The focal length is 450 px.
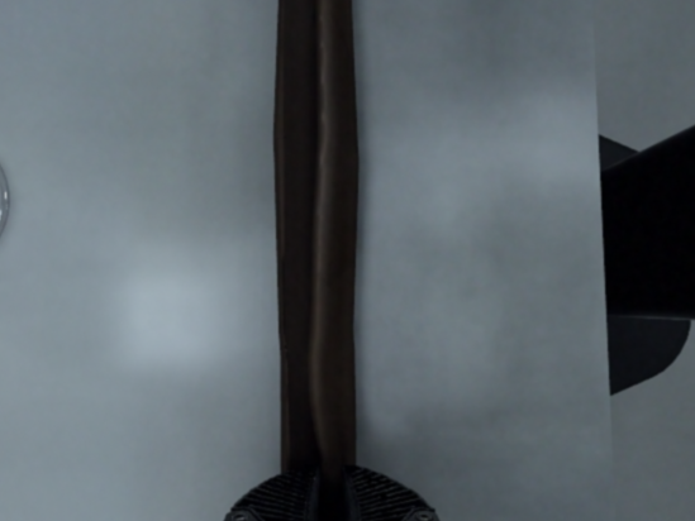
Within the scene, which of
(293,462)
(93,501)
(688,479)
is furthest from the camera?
(688,479)

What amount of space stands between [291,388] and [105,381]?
10.2 cm

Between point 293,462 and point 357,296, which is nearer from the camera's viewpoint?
point 293,462

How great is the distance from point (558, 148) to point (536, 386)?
0.119 m

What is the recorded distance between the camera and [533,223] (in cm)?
22.8

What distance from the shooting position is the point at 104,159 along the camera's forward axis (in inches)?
8.78

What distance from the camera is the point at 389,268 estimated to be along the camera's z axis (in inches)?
8.78

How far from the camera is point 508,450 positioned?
21.7 centimetres

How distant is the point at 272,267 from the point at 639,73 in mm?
1136

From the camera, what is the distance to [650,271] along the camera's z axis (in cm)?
38.4

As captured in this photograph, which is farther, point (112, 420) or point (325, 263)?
point (112, 420)

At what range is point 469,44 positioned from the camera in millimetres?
236

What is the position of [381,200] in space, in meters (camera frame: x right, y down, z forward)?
(0.017, -0.030, 0.226)

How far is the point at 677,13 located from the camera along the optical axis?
1.048 meters

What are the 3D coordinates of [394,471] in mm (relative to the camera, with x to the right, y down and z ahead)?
(22, 102, 214)

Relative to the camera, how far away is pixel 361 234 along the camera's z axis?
0.224 meters

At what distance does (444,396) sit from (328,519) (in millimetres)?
85
